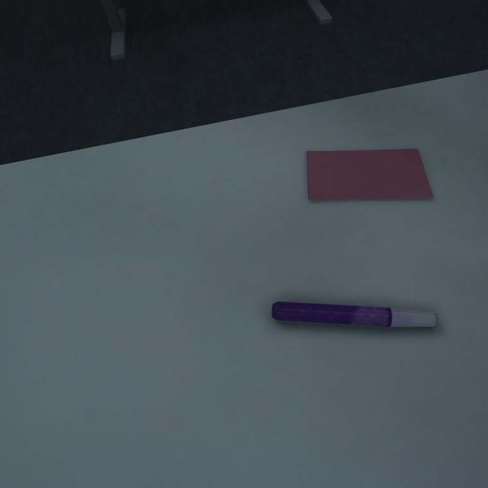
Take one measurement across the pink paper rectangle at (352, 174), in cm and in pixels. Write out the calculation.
Actual size ≈ 12.3 cm
Edges: (306, 175), (425, 173)
Size in pixels = √((425 - 306)² + (175 - 173)²) = 119 px
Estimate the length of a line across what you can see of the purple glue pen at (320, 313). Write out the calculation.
Actual size ≈ 9.2 cm
Edges: (271, 311), (391, 317)
Size in pixels = √((391 - 271)² + (317 - 311)²) = 120 px
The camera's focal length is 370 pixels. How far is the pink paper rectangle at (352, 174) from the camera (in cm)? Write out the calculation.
Distance = focal length · actual size / size in pixels = 370 · 12.3 / 119 = 38.2 cm
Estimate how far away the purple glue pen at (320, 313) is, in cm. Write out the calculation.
Distance = focal length · actual size / size in pixels = 370 · 9.2 / 120 = 28.4 cm
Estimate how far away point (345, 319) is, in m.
0.288
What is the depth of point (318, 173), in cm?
40.0
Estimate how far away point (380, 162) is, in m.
0.404
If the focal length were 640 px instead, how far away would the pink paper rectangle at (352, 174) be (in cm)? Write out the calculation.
Distance = focal length · actual size / size in pixels = 640 · 12.3 / 119 = 66.2 cm
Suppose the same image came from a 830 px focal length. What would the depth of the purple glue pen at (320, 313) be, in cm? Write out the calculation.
Distance = focal length · actual size / size in pixels = 830 · 9.2 / 120 = 63.6 cm
